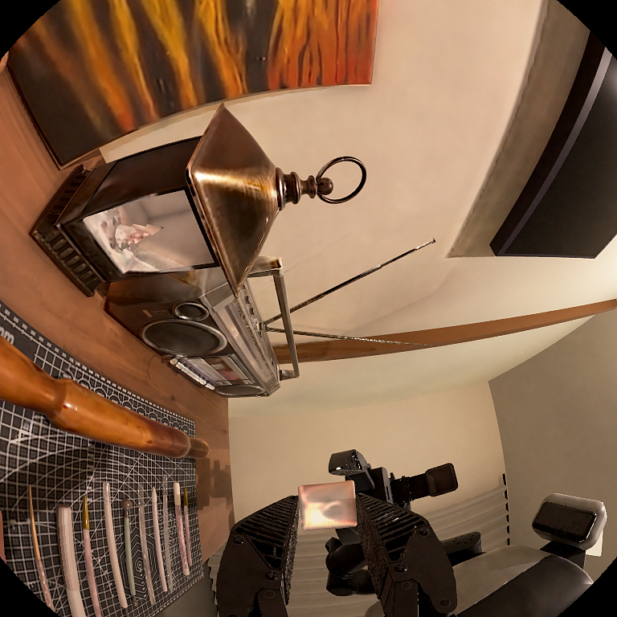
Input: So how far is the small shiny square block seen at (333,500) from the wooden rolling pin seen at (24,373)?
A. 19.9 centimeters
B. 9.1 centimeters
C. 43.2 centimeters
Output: A. 19.9 centimeters
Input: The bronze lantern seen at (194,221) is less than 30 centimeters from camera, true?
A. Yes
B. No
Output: A. Yes
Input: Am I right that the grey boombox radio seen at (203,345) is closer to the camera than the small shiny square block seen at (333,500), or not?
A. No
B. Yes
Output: A. No
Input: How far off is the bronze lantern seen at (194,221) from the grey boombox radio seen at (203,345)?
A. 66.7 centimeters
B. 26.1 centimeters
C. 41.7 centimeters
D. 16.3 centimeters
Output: D. 16.3 centimeters
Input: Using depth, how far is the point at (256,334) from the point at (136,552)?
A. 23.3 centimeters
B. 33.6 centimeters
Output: B. 33.6 centimeters
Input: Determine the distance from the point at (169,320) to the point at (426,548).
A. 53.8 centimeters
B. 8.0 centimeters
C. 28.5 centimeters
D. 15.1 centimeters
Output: C. 28.5 centimeters
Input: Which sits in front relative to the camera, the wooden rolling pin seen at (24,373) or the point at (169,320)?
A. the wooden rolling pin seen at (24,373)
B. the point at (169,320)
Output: A. the wooden rolling pin seen at (24,373)
